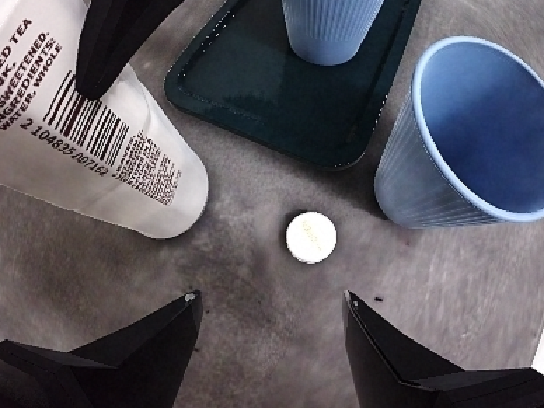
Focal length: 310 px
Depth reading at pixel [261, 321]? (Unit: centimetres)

Around 18.3 centimeters.

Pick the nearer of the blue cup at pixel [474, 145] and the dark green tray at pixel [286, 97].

The blue cup, it seems.

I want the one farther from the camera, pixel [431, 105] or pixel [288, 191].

It would be pixel [288, 191].

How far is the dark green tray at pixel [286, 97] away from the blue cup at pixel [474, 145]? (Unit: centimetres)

About 13.0 centimeters apart.

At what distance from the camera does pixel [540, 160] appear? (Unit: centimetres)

Roughly 10.3 centimeters.

